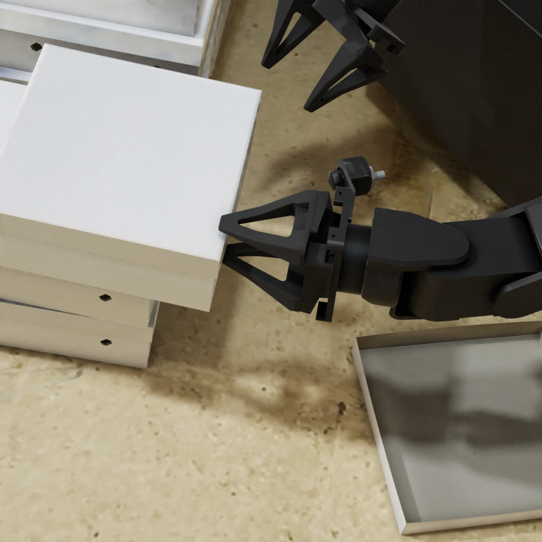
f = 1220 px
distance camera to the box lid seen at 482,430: 117.9 centimeters.
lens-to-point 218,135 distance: 105.4 centimeters.
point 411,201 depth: 134.4 centimeters.
